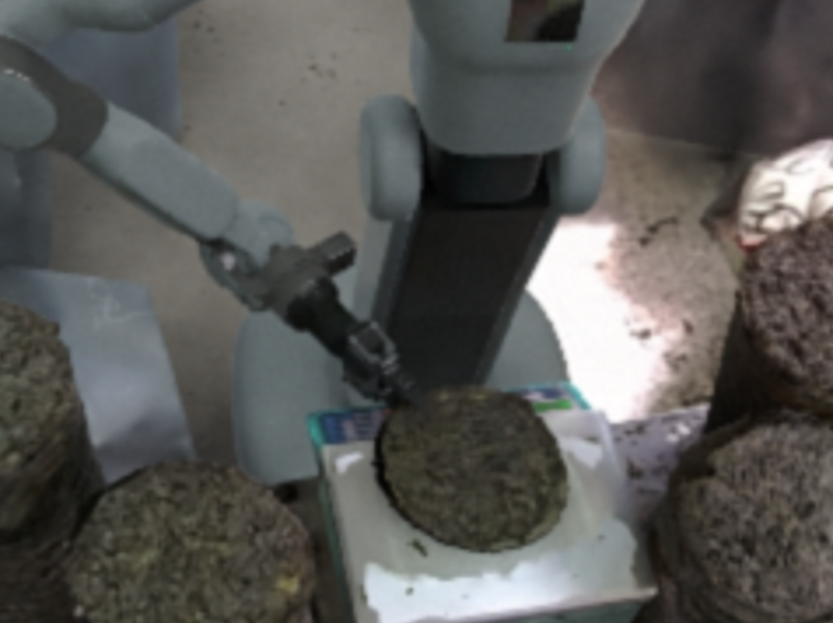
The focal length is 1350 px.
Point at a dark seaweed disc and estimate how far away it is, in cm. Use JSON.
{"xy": [470, 484], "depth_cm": 144.9}
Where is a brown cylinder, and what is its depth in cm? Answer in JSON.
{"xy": [768, 383], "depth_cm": 137.7}
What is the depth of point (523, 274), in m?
1.76
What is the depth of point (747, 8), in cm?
252.4
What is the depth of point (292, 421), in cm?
211.5
